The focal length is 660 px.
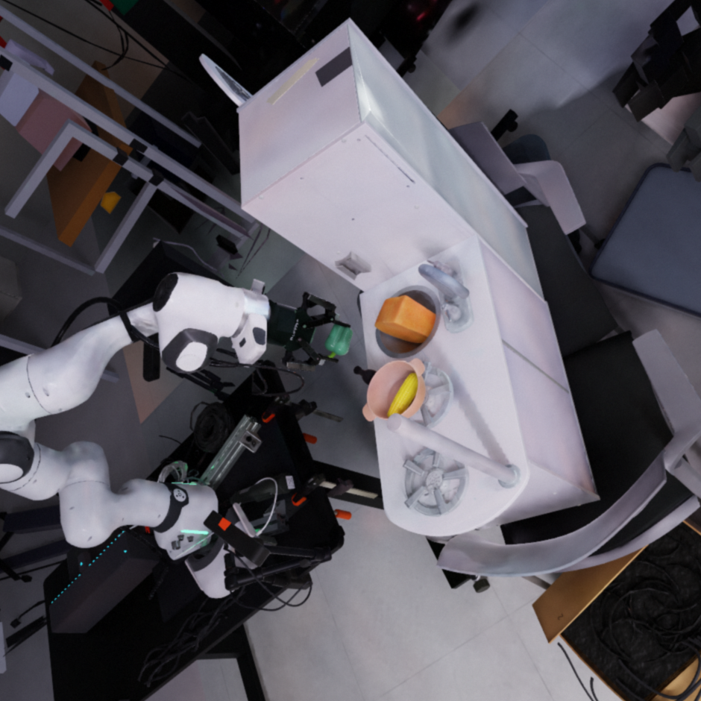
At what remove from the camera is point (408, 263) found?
1.429 m

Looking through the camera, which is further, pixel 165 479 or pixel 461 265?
pixel 165 479

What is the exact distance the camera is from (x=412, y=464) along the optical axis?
123.4 cm

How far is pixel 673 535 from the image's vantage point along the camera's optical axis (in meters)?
1.466

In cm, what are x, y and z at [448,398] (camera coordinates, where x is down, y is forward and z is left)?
(9.3, 124.9, -18.7)

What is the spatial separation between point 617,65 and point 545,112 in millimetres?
267

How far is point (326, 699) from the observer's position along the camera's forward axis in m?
2.220

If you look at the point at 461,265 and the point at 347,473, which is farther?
the point at 347,473

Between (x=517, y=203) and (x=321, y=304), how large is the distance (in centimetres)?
109.8

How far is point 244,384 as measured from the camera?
1.876m

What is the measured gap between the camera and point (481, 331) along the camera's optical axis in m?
1.270

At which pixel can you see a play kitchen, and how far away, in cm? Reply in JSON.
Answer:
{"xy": [329, 116], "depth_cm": 115.4}

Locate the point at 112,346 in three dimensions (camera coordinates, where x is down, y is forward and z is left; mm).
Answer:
(-6, 1204, 434)

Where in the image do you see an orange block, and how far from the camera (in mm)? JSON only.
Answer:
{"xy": [417, 317], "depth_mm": 1339}

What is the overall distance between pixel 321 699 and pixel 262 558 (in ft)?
4.613

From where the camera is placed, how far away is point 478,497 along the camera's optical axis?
1.150 metres

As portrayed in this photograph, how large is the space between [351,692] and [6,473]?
1.525 m

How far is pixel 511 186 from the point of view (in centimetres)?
169.2
